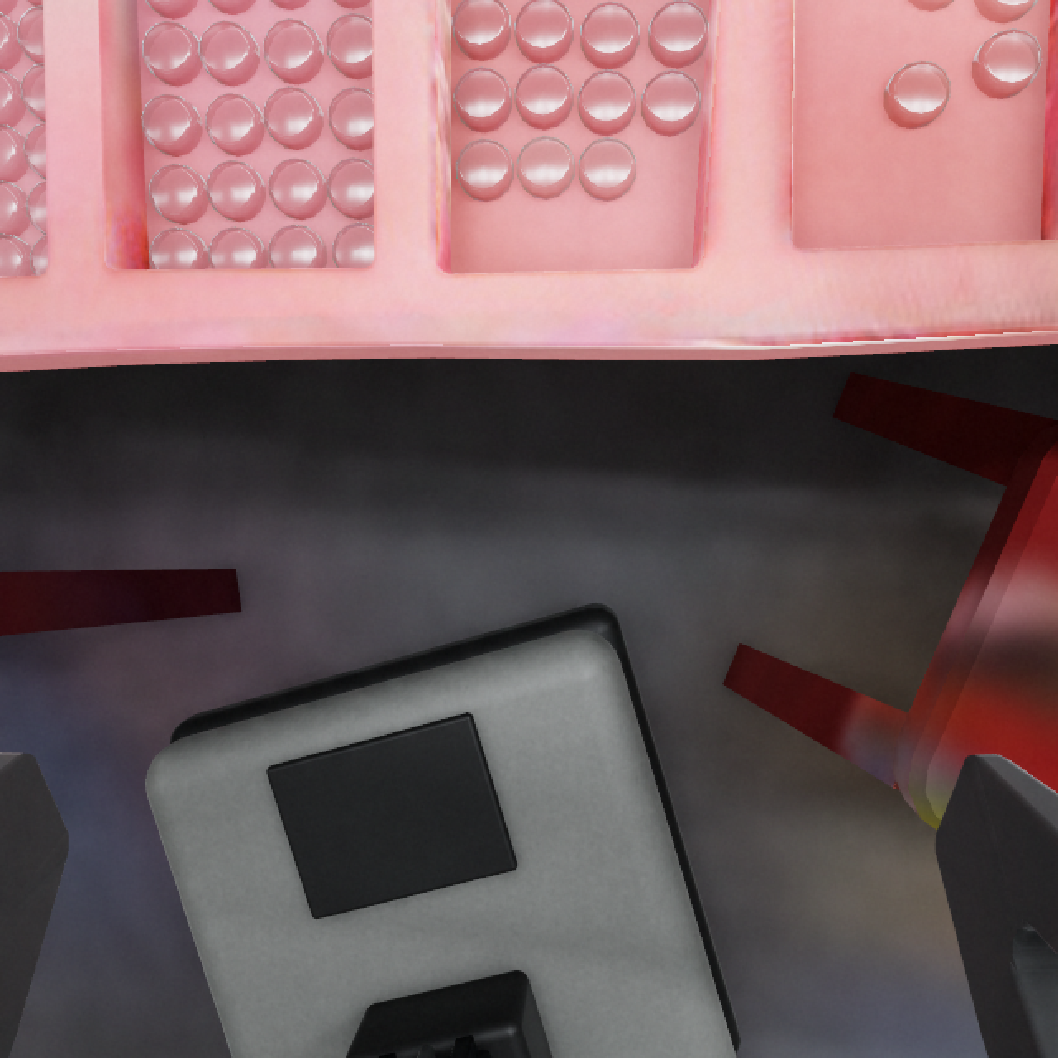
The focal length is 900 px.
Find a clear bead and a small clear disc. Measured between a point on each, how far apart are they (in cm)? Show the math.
Clear bead: at (476, 176), depth: about 21.9 cm
Small clear disc: at (919, 96), depth: about 20.9 cm
Gap across the image: about 10.4 cm
Depth gap = 21.9 - 20.9 = 1.0 cm
Straight-line distance = sqrt(gap across the image^2 + depth gap^2) = sqrt(10.4^2 + 1.0^2) = 10.4 cm
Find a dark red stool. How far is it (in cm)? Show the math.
Pixel: (109, 594)
Edges: (118, 570), (120, 623)
Size in pixels = sqrt((120 - 118)^2 + (623 - 570)^2) = 53 px
Physical size: about 4.8 cm
Depth = focal length * physical size / size in pixels = 900 * 4.8 / 53 = 81.5 cm
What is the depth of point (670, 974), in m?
0.82
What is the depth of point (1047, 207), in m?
0.21
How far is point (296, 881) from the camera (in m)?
0.84
